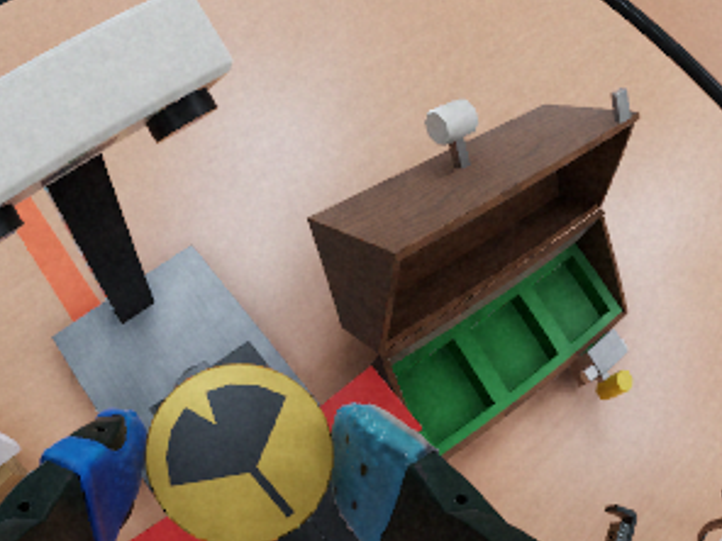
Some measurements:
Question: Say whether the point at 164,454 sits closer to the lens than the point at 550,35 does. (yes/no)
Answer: yes

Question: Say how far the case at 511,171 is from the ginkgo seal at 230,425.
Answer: 17.6 centimeters

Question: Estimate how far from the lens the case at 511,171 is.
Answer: 23.8 centimeters

